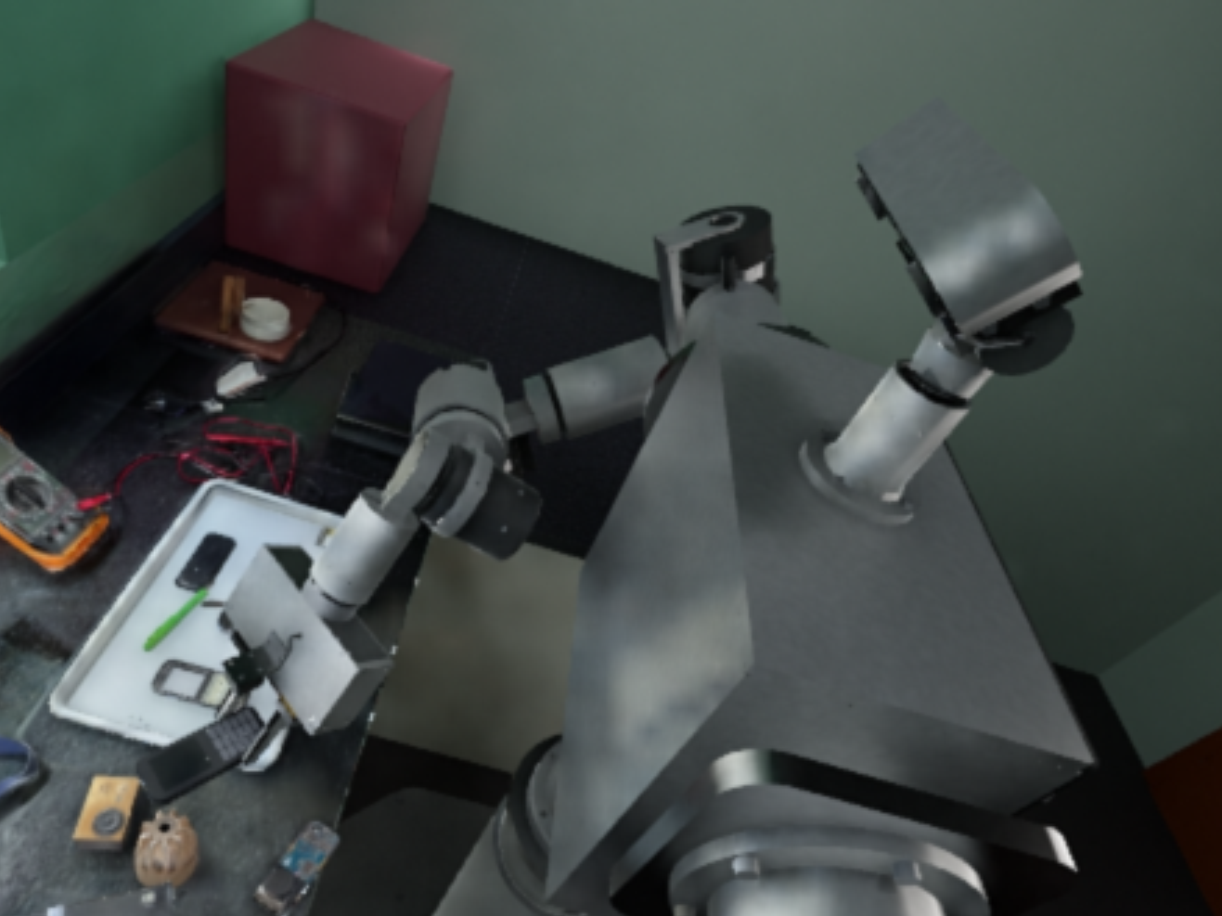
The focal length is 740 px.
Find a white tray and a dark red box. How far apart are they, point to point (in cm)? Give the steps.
White tray: pixel (232, 510), depth: about 103.2 cm
Dark red box: pixel (302, 179), depth: about 138.8 cm
Difference across the image: about 61.7 cm
Depth difference = 138.8 - 103.2 = 35.6 cm
Total distance = sqrt(difference across the image^2 + depth difference^2) = sqrt(61.7^2 + 35.6^2) = 71.2 cm
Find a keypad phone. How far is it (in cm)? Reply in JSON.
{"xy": [235, 733], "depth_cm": 65.1}
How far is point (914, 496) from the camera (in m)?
0.423
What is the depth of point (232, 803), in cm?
76.8
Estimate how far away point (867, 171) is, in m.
0.354
